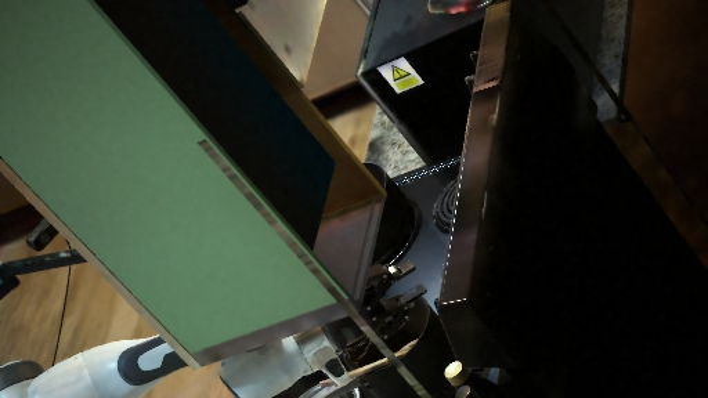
the surface at (56, 129) distance to camera: 2.78 m.
real distance the cabinet door located at (181, 351) to the surface at (266, 364): 0.32 m.
the cabinet door located at (181, 351) depth value: 3.06 m.
the surface at (618, 231) distance to camera: 3.85 m.
measured depth of the surface at (621, 87): 4.01 m.
the surface at (434, 54) distance from viewpoint: 3.96 m.
the surface at (553, 199) depth: 3.60 m.
the surface at (653, 326) camera depth: 3.84 m.
